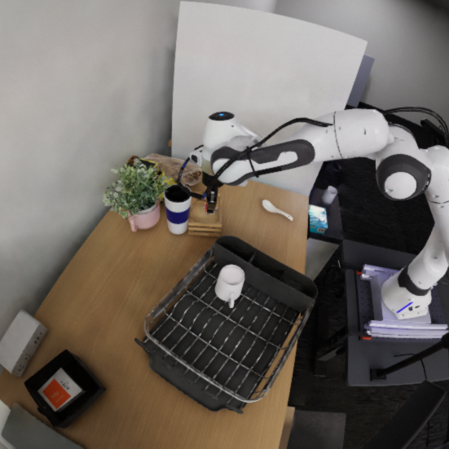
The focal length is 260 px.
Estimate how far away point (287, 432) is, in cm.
52.4
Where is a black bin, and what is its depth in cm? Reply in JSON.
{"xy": [81, 373], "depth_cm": 45.3}
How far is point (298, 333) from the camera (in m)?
0.544
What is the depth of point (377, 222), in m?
2.234
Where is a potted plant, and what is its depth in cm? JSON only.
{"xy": [136, 211], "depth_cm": 78.1}
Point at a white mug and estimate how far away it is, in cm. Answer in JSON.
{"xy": [225, 288], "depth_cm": 62.3}
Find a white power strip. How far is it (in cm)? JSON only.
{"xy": [9, 349], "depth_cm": 38.8}
